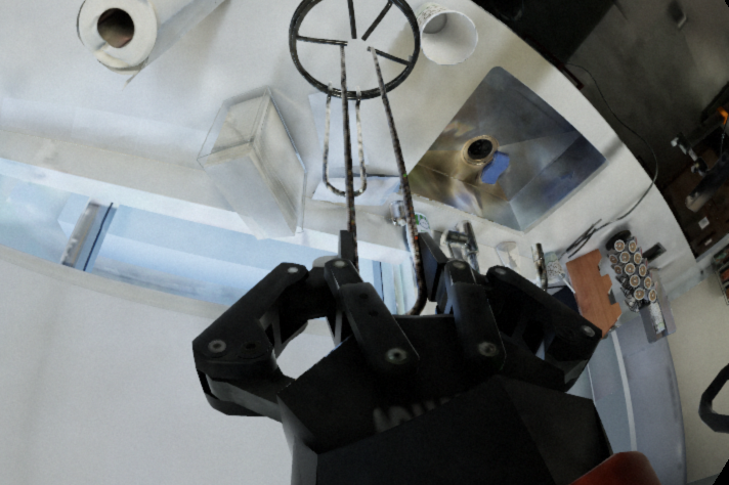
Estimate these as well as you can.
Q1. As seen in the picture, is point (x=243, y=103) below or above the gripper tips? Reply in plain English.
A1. Point (x=243, y=103) appears above the gripper tips in the picture.

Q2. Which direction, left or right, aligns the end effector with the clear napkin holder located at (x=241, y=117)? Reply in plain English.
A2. With the gripper as reference, the clear napkin holder located at (x=241, y=117) sits to the left.

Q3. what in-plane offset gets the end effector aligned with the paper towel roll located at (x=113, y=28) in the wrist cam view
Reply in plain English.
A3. Getting the TCP in line with the paper towel roll located at (x=113, y=28) takes 248 mm left and 185 mm up.

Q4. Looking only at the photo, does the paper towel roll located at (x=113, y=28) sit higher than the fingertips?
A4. Yes.

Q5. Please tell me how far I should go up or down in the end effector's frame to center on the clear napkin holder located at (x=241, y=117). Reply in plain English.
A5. The end-effector-frame vertical offset from the gripper line to the clear napkin holder located at (x=241, y=117) comes out to 70 mm up.

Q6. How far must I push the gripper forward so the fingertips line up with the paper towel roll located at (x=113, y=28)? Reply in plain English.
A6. Only counting the approach direction, the paper towel roll located at (x=113, y=28) is forward of the fingertip plane by 120 mm.

